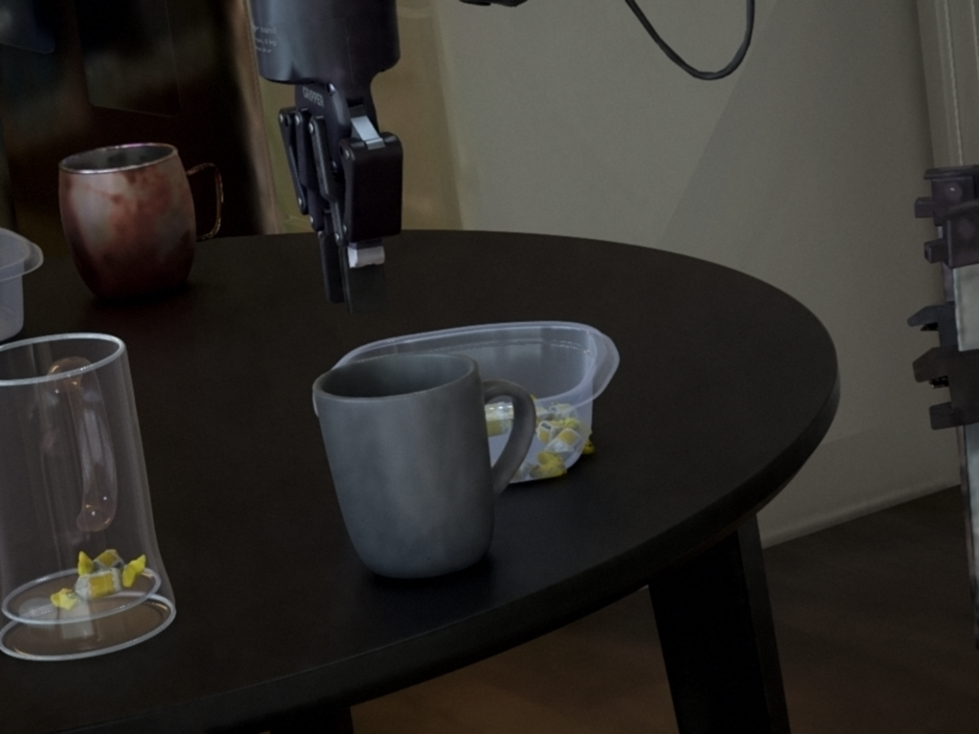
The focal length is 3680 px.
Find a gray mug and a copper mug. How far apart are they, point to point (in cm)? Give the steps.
Gray mug: pixel (432, 429), depth ≈ 192.2 cm
Copper mug: pixel (135, 205), depth ≈ 261.7 cm
Gap in the image plane ≈ 26.7 cm
Depth gap = 261.7 − 192.2 = 69.5 cm
Total distance = √(gap in the image plane² + depth gap²) = √(26.7² + 69.5²) = 74.5 cm
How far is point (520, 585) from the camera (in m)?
1.926
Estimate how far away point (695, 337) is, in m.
2.348
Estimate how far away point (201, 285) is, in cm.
266.9
